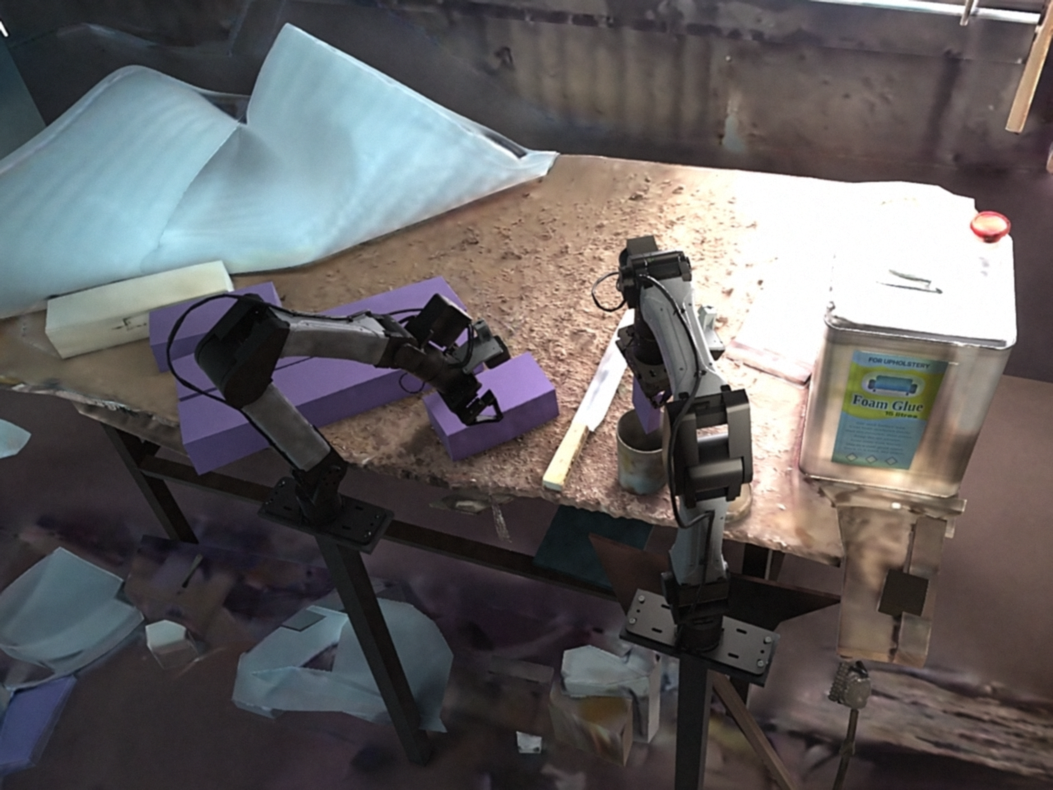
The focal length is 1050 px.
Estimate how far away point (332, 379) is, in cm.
179.4
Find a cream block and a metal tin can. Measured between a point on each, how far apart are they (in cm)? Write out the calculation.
Cream block: pixel (72, 323), depth ~ 194.7 cm
Metal tin can: pixel (911, 291), depth ~ 142.4 cm
Offset in the image plane ~ 136.8 cm
Depth offset = 194.7 - 142.4 = 52.3 cm
Distance = sqrt(offset in the image plane**2 + depth offset**2) = sqrt(136.8**2 + 52.3**2) = 146.5 cm
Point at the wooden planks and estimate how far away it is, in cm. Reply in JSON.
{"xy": [1020, 102], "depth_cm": 218.8}
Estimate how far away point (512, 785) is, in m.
2.324
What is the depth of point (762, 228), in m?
2.055
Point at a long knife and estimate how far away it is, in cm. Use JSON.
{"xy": [612, 374], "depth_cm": 181.8}
